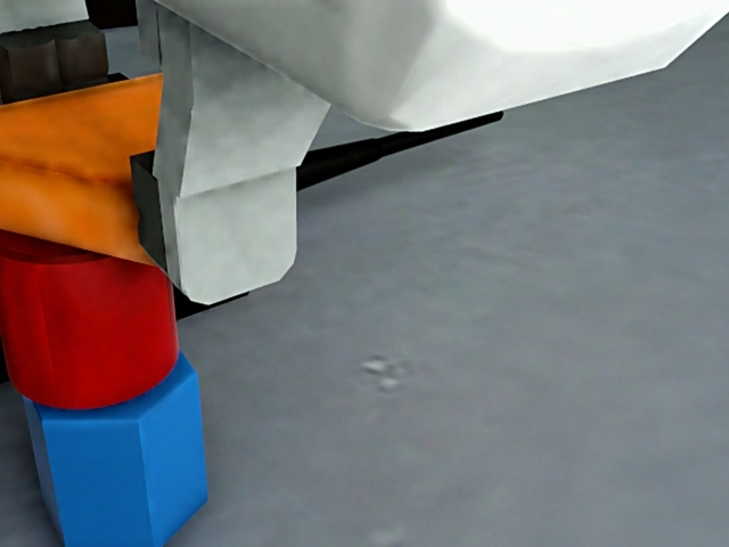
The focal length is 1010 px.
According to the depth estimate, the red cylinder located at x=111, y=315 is 16.6 centimetres from the camera.
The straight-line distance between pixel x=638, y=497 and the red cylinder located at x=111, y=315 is 11.3 centimetres.
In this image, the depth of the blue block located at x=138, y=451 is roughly 17.6 centimetres.
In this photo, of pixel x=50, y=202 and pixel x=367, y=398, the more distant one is pixel x=367, y=398.
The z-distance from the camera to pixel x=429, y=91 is 6.7 centimetres.
